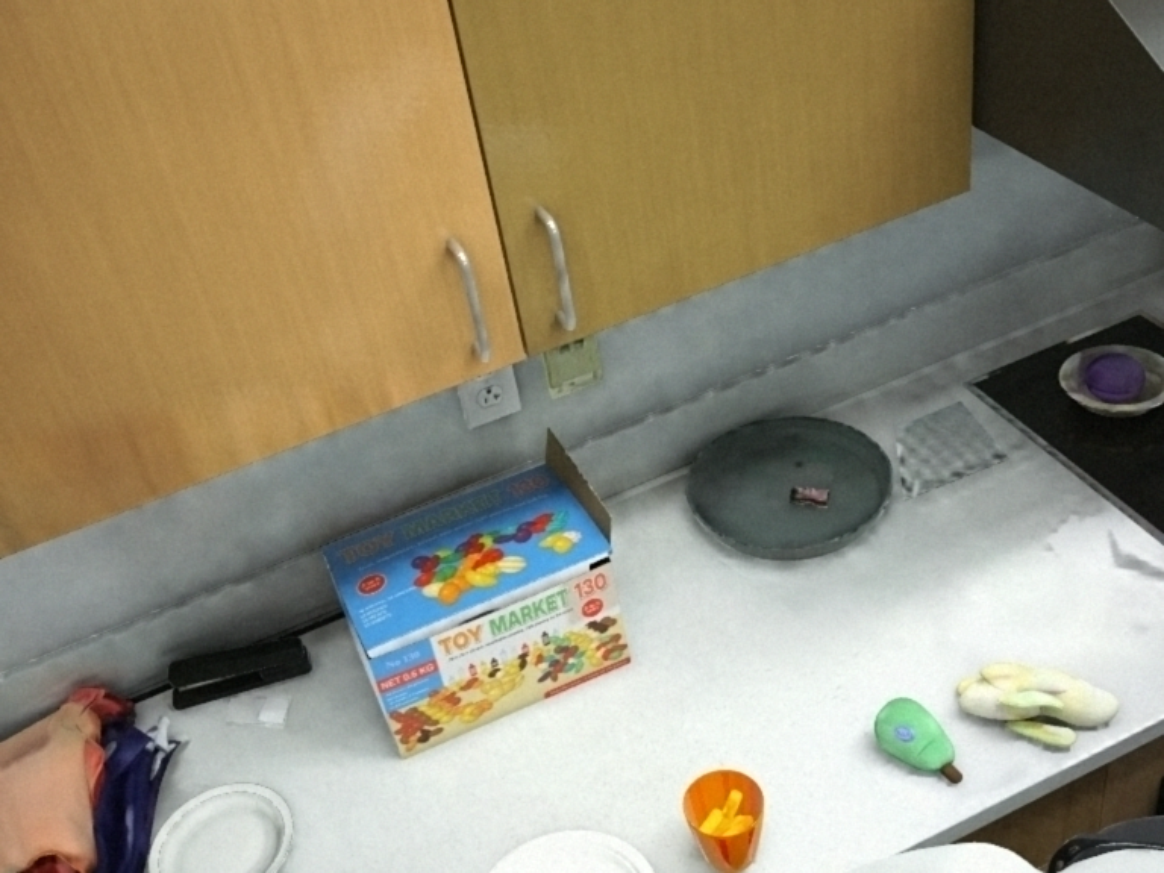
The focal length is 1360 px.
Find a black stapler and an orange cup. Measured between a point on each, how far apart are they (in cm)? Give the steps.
Black stapler: pixel (240, 664), depth ≈ 159.9 cm
Orange cup: pixel (696, 807), depth ≈ 133.2 cm
Offset across the image ≈ 52.1 cm
Depth offset = 159.9 - 133.2 = 26.7 cm
Total distance = sqrt(offset across the image^2 + depth offset^2) = sqrt(52.1^2 + 26.7^2) = 58.5 cm
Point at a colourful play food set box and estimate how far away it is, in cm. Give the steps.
Location: (475, 579)
Edges: (356, 645), (610, 536)
Size in the image = sqrt((610 - 356)^2 + (645 - 536)^2) = 276 px
Physical size ≈ 29.2 cm
Distance = focal length * physical size / size in the image = 1360 * 29.2 / 276 = 143.9 cm
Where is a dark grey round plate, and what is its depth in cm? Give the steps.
Location: (725, 482)
Edges: (685, 488), (892, 488)
Size in the image = 892 - 685 = 207 px
Physical size ≈ 25.9 cm
Distance = focal length * physical size / size in the image = 1360 * 25.9 / 207 = 170.2 cm
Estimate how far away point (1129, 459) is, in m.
1.694
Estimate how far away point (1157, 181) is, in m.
1.064
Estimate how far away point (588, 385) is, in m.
1.697
